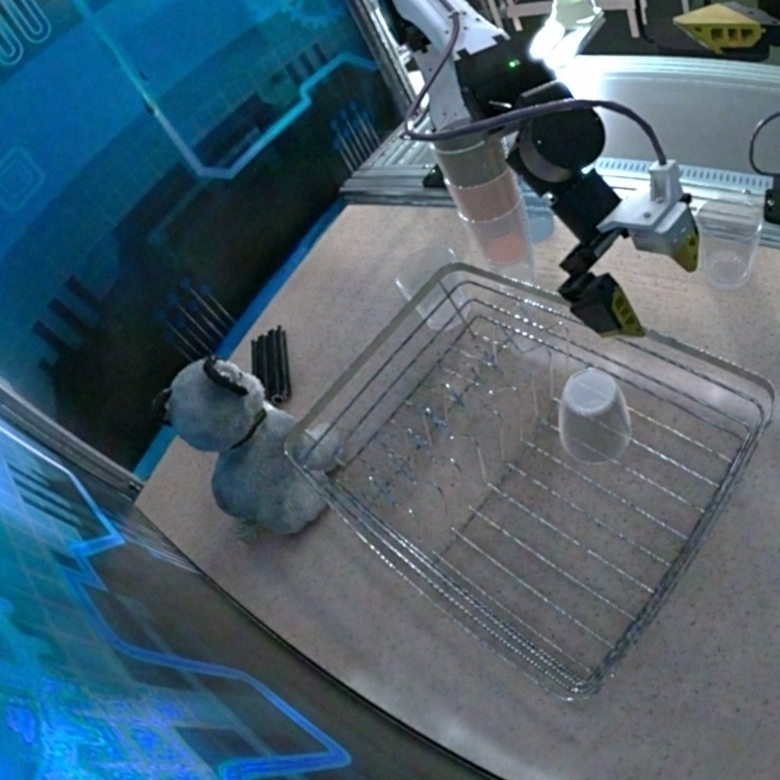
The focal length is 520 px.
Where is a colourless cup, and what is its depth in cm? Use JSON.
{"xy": [586, 399], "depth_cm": 44.6}
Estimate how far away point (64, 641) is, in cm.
21.6
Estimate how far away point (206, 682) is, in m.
0.298
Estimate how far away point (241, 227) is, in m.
0.883
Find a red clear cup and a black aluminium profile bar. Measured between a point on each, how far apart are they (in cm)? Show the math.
Red clear cup: at (498, 198), depth ~ 56.1 cm
Black aluminium profile bar: at (263, 357), depth ~ 78.6 cm
Gap across the image ~ 38.6 cm
Depth gap = 78.6 - 56.1 = 22.5 cm
Straight-line distance = sqrt(gap across the image**2 + depth gap**2) = sqrt(38.6**2 + 22.5**2) = 44.7 cm
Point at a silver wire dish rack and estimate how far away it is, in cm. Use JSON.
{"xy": [736, 460], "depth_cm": 41.3}
